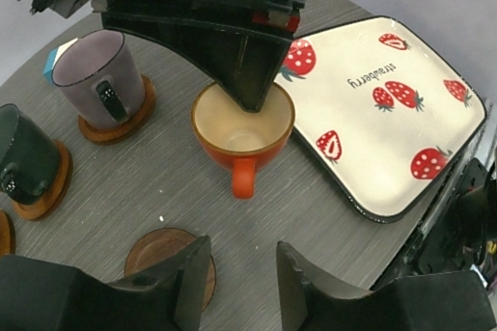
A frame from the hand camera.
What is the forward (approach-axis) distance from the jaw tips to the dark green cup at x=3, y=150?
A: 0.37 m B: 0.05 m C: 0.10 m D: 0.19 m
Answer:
C: 0.10 m
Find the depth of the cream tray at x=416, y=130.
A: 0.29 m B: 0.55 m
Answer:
A: 0.29 m
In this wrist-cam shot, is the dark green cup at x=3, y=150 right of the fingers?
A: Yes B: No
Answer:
B: No
